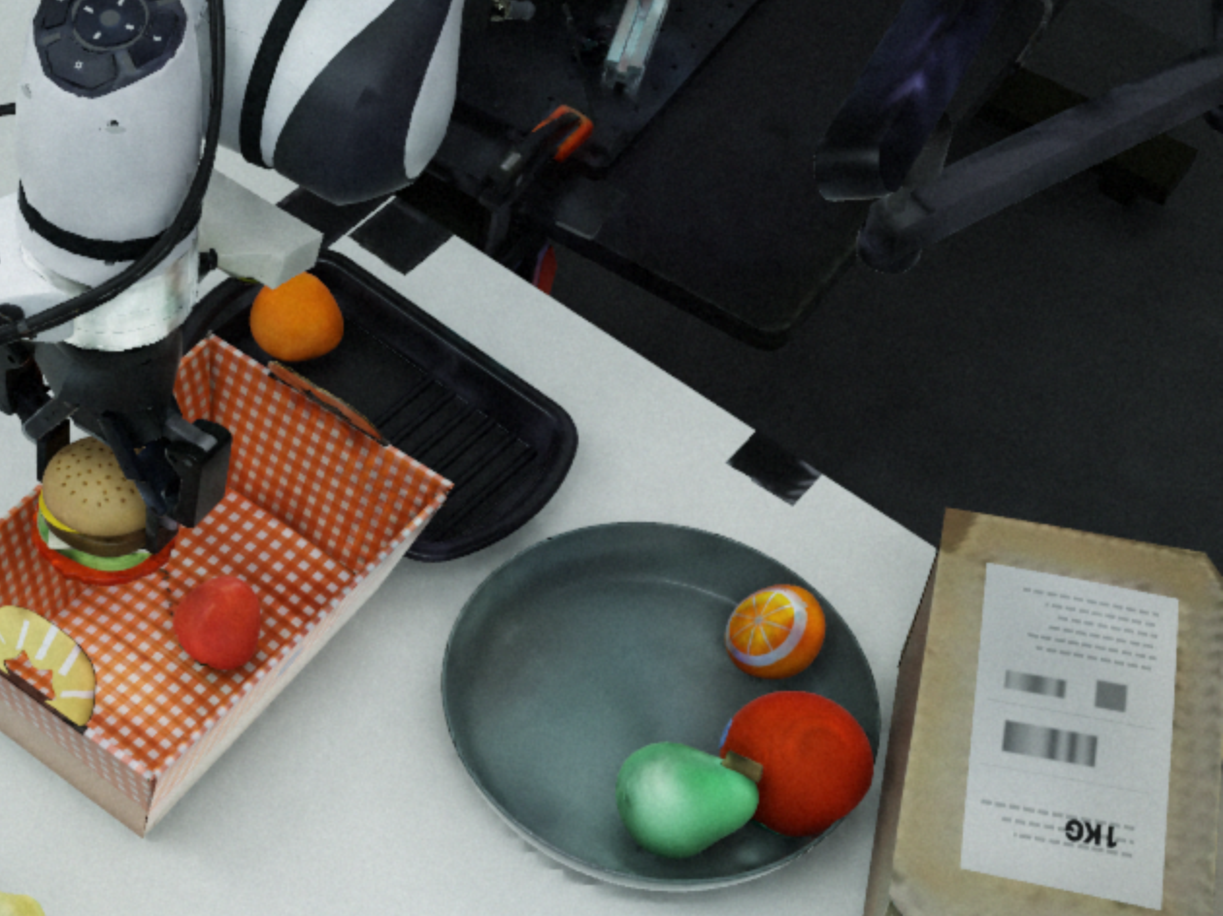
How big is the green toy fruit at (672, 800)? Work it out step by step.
Physical size ~ 7.4 cm
Edges: (615, 791), (753, 813)
Apparent size = sqrt((753 - 615)**2 + (813 - 791)**2) = 140 px
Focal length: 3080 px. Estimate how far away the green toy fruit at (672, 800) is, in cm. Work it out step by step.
Depth = focal length * physical size / apparent size = 3080 * 7.4 / 140 = 162.8 cm
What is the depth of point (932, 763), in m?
1.618
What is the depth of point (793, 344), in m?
2.967
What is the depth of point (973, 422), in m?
2.917
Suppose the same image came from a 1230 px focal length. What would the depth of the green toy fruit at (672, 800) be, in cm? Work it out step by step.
Depth = focal length * physical size / apparent size = 1230 * 7.4 / 140 = 65.0 cm
